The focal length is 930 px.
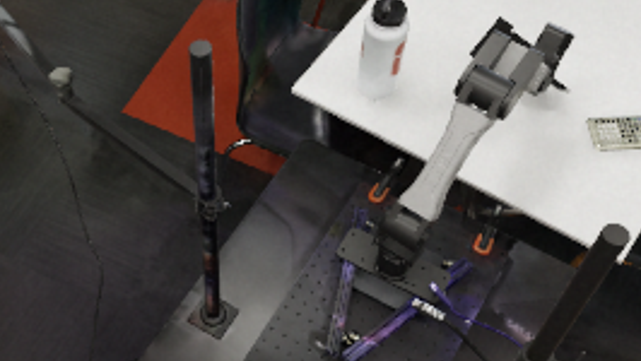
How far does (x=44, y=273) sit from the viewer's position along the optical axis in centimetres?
259.9

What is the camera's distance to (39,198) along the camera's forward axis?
107.78 inches

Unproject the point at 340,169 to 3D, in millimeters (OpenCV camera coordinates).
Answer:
(36, -21, 1891)

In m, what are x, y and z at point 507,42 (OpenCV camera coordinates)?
(0.294, -0.224, 1.593)

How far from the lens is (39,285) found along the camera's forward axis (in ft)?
8.453

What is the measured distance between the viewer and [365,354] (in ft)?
5.415

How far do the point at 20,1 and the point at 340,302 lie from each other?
203.3 cm

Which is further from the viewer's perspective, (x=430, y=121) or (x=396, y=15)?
(x=430, y=121)

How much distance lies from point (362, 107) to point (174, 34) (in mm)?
1239

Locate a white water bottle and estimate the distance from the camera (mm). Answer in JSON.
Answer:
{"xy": [381, 49], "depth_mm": 1969}

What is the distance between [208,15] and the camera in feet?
10.475

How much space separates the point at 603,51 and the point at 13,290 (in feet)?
5.395

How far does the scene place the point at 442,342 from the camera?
5.538 feet

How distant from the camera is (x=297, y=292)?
1718 mm

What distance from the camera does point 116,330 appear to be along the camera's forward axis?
252.0cm

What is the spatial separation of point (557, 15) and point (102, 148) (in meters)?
1.373
